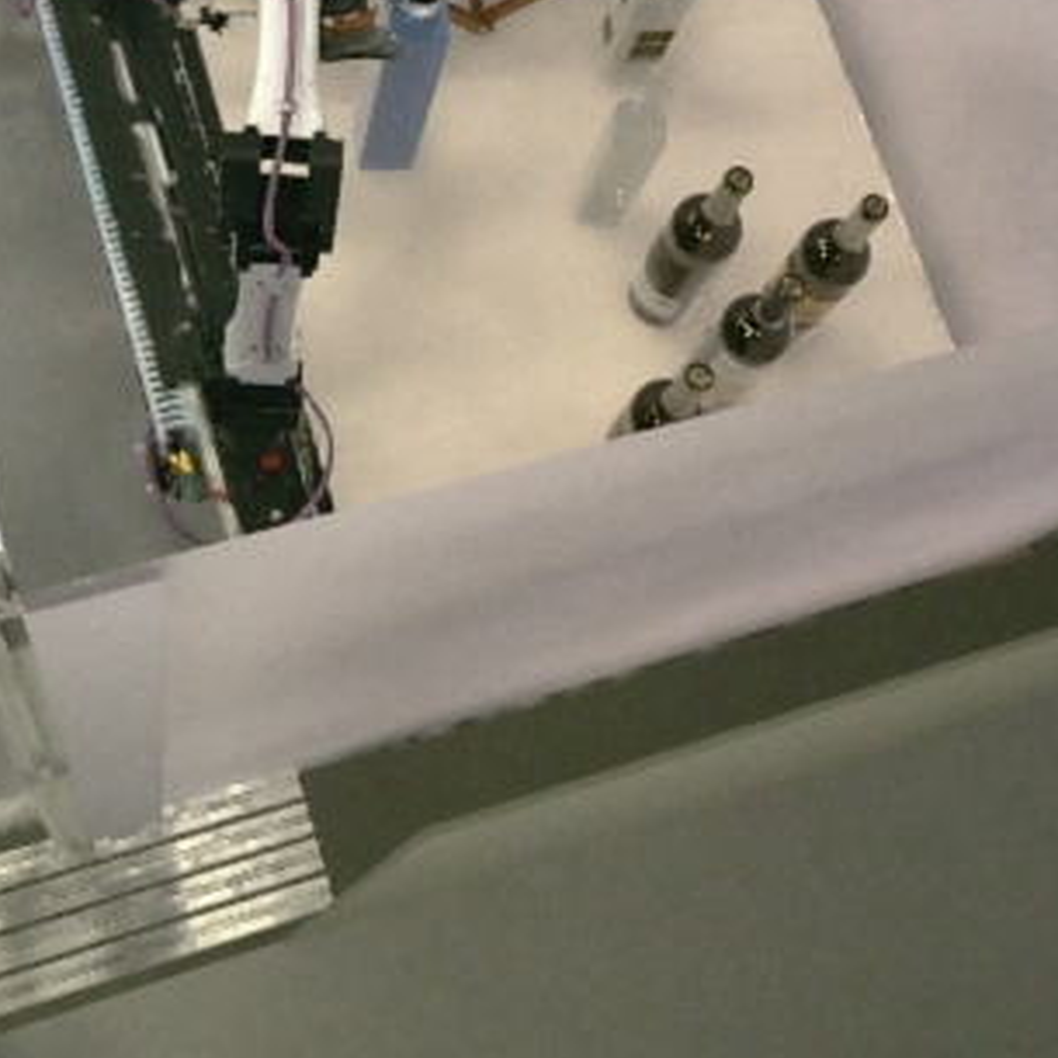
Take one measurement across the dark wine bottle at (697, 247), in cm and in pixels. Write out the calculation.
Physical span ≈ 7.2 cm
Edge pixels: (666, 224), (724, 268)
Span in pixels = √((724 - 666)² + (268 - 224)²) = 73 px
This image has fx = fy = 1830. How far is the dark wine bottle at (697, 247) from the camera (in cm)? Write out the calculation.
Depth = focal length × physical span / span in pixels = 1830 × 7.2 / 73 = 180.5 cm
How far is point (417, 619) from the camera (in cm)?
119.4
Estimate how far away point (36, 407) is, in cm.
177.1
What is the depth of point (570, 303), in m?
1.93
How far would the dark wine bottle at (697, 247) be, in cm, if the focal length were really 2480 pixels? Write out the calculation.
Depth = focal length × physical span / span in pixels = 2480 × 7.2 / 73 = 244.6 cm
